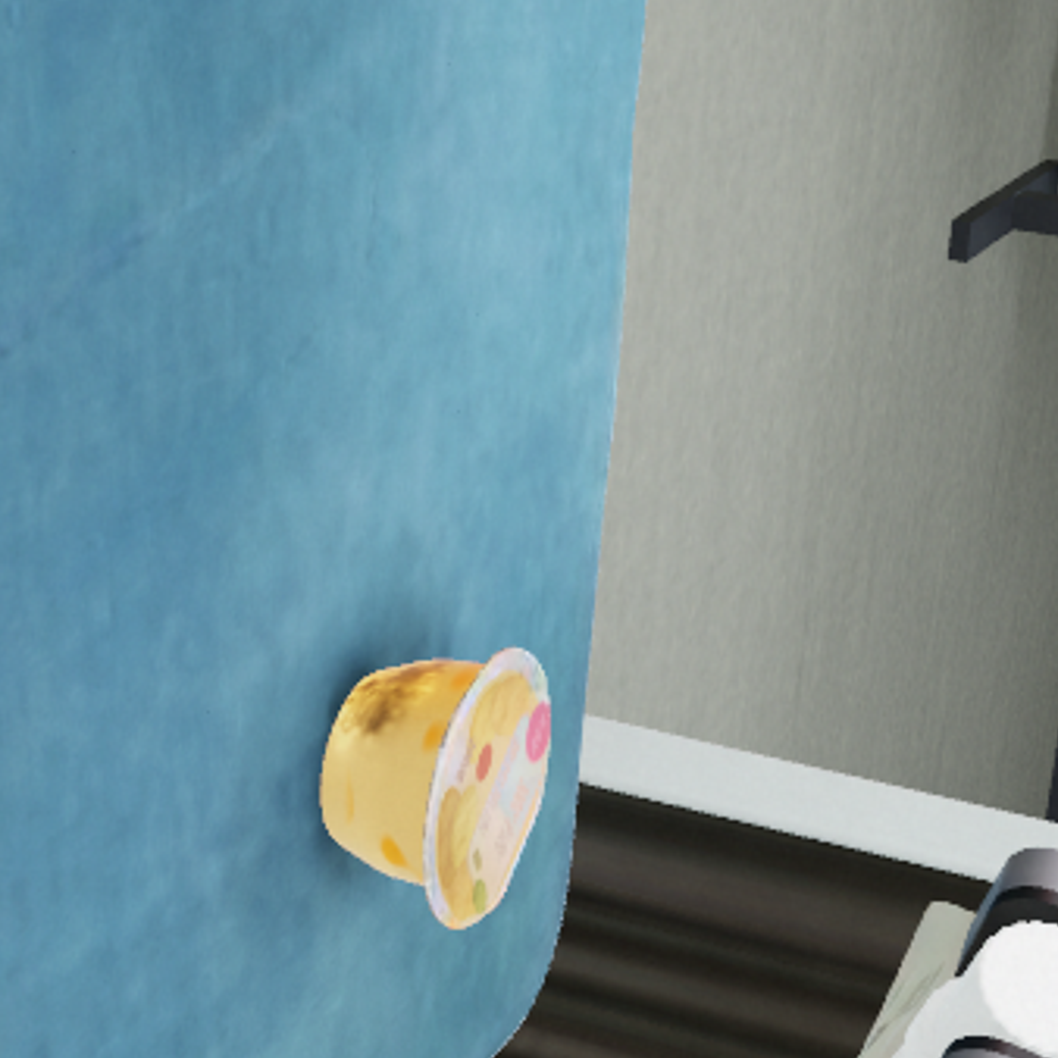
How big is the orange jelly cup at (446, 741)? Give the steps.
Physical size ≈ 7.2 cm
Endpoints: (391, 876), (478, 664)
Apparent size = √((478 − 391)² + (876 − 664)²) = 229 px
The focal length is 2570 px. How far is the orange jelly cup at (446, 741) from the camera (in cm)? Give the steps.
Depth = focal length × physical size / apparent size = 2570 × 7.2 / 229 = 80.8 cm
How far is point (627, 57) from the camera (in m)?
0.902
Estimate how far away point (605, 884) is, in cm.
157.3
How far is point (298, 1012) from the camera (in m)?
0.825
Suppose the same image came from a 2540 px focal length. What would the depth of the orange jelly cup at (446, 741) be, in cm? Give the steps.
Depth = focal length × physical size / apparent size = 2540 × 7.2 / 229 = 79.9 cm
